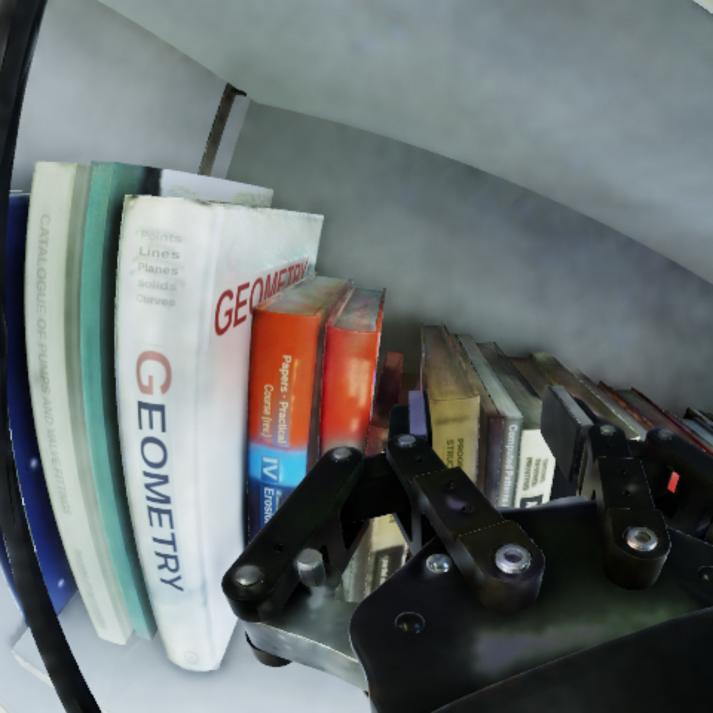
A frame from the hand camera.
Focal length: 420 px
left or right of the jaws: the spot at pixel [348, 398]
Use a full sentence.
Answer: Compared with the jaws, the spot at pixel [348, 398] is off to the left.
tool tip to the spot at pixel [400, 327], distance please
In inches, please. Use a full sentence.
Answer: The spot at pixel [400, 327] sits 9 in from the gripper's fingertips.
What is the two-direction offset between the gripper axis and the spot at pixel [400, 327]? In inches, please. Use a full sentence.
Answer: The sideways and vertical offset from the gripper's axis to the spot at pixel [400, 327] is 1 in to the left and 1 in down.
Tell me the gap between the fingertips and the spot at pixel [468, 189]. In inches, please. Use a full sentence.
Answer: The gap from the gripper tips to the spot at pixel [468, 189] is around 10 in.
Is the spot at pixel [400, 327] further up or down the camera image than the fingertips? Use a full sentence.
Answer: In the camera image, the spot at pixel [400, 327] appears further up.
